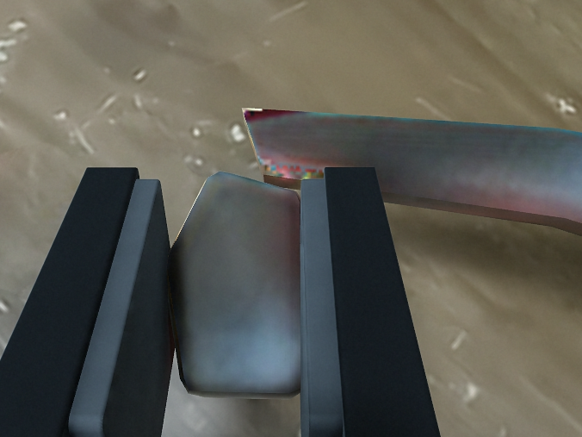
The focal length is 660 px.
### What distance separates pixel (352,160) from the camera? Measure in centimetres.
10.4 centimetres.

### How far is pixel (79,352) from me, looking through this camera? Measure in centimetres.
6.3 centimetres.

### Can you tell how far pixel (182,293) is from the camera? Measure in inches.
3.5 inches.

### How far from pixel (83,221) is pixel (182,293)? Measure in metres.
0.018 metres.

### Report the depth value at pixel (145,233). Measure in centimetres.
7.7 centimetres.

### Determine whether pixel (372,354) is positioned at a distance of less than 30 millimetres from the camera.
No.

